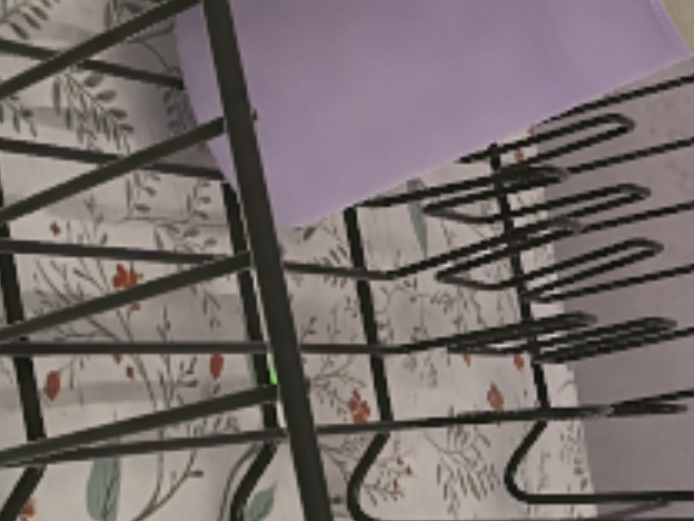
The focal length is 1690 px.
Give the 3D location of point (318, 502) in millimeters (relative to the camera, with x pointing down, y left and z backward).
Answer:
(43, 5, -296)

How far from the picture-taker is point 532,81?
45.6 cm

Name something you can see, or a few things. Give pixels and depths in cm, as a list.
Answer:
- black dish rack [245, 158]: 30.5 cm

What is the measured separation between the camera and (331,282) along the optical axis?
23.48 inches

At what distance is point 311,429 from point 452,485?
35.7cm

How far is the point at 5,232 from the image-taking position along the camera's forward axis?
15.56 inches

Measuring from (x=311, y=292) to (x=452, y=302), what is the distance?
121 mm

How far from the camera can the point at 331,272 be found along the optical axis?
532mm

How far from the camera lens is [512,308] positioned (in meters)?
0.748

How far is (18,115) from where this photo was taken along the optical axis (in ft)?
1.484

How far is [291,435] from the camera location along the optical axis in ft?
0.979

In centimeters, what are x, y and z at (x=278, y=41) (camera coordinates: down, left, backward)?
(-5.9, 1.9, -46.6)

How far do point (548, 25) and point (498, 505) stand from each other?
0.287 metres

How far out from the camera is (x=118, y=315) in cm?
47.2
